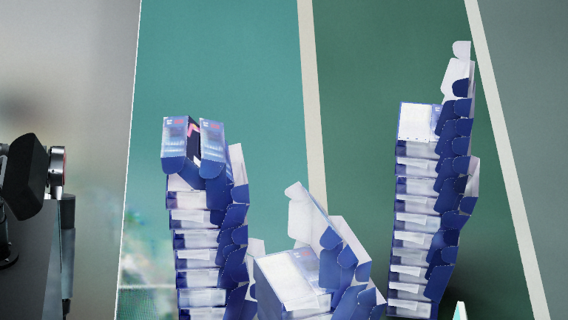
spatial distance the spot at (542, 308) to the open blue box @ (314, 272) ... 0.79 m.
dist the spot at (289, 26) to the spot at (250, 84) ... 0.30 m.
the open blue box @ (314, 272)/the spot at (350, 130) closer to camera ... The open blue box @ (314, 272).
the spot at (250, 84) distance from lens ... 4.46 m.
the spot at (350, 130) distance from the spot at (4, 147) ... 1.40 m.
the spot at (542, 308) z-depth ... 3.77 m.
